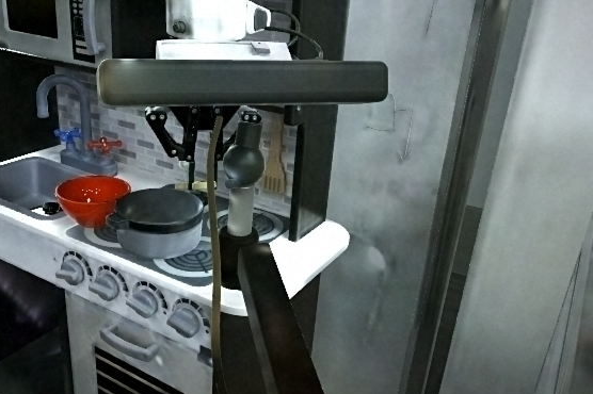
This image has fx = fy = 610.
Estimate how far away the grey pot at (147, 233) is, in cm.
81.5
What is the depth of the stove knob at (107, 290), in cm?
88.1
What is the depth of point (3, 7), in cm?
101.9
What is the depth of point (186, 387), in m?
0.850
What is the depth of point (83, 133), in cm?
108.8
